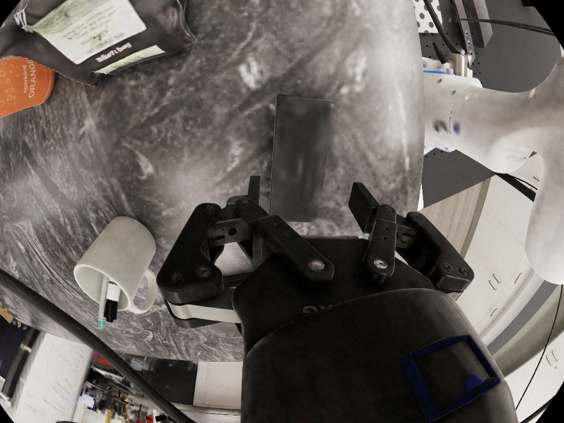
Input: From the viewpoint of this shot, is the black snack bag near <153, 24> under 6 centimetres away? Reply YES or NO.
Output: NO
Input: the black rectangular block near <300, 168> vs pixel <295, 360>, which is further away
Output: The black rectangular block near <300, 168>, by depth.
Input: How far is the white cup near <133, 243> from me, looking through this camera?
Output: About 23.1 centimetres.
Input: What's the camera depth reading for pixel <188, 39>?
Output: I'd say 14.9 centimetres.
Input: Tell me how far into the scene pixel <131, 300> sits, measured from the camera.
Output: Estimated at 20.4 centimetres.
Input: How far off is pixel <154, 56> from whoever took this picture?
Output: Estimated at 15.2 centimetres.
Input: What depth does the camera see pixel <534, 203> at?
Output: Somewhere near 14.7 centimetres.
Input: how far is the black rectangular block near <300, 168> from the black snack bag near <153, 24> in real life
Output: roughly 17.6 centimetres
